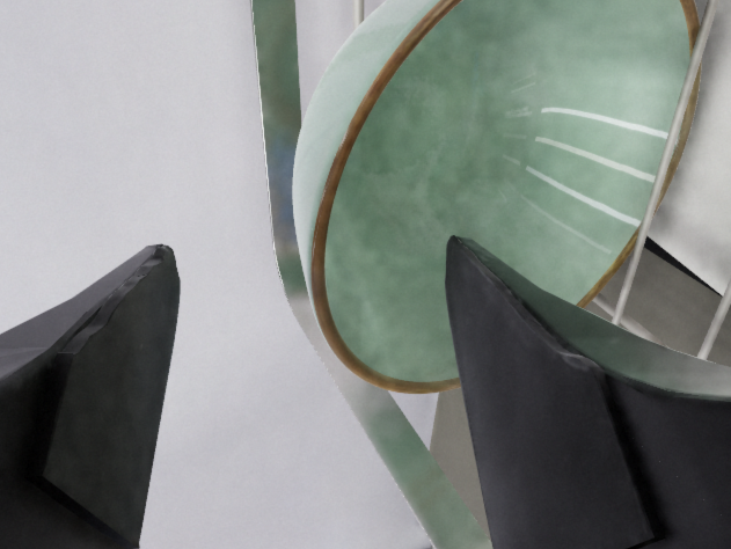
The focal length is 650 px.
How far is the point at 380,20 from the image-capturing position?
0.435 feet

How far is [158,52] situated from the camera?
0.22 metres

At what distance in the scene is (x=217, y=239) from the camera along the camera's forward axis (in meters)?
0.28

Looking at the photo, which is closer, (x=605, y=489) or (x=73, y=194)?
(x=605, y=489)

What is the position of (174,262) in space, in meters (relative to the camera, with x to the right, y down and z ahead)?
(-0.042, -0.003, 0.143)

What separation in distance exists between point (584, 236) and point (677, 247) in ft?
0.10

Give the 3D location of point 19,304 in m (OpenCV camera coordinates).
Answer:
(-0.138, 0.011, 0.256)

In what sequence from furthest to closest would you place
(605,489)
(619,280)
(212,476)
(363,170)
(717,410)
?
(212,476) > (619,280) > (363,170) > (605,489) > (717,410)

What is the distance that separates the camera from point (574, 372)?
0.278 ft

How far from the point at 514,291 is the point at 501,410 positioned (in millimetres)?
21

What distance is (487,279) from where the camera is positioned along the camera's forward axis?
12.0 centimetres

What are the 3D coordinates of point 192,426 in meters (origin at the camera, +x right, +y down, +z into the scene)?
(-0.092, 0.081, 0.350)

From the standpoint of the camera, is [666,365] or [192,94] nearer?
[666,365]

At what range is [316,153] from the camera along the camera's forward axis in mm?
131

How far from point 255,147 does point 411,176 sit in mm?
81

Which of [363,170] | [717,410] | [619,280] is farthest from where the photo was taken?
[619,280]

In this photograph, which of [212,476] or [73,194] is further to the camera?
[212,476]

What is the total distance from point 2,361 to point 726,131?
0.18 m

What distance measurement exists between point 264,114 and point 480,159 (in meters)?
0.07

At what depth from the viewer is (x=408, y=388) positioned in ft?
0.58

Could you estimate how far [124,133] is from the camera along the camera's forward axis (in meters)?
0.23

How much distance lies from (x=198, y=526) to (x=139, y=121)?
0.28 meters

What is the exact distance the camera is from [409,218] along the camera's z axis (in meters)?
0.21
